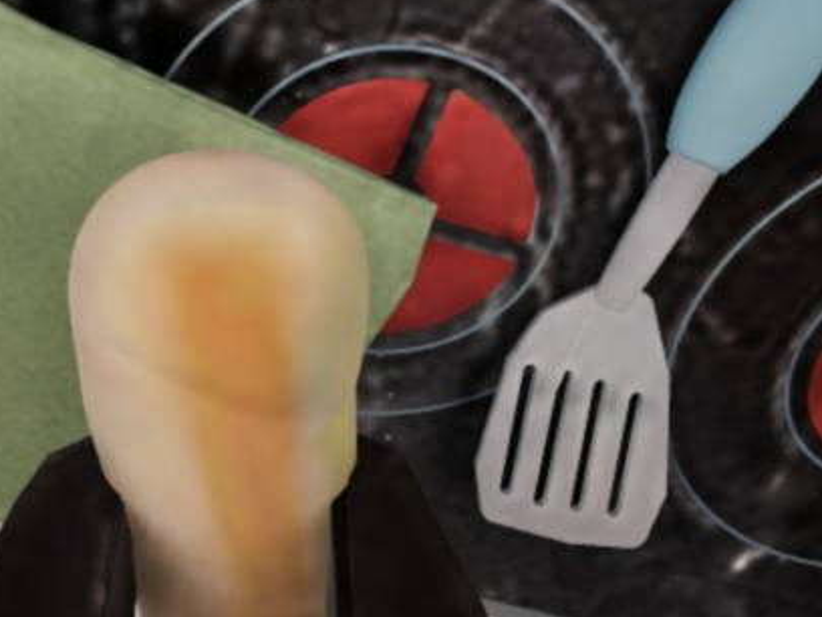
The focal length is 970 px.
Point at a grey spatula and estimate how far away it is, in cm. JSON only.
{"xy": [764, 55], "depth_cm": 15.2}
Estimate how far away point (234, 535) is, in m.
0.123
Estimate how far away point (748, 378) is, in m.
0.190
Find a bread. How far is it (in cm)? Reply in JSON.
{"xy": [174, 263], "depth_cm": 10.7}
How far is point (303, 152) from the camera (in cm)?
16.3
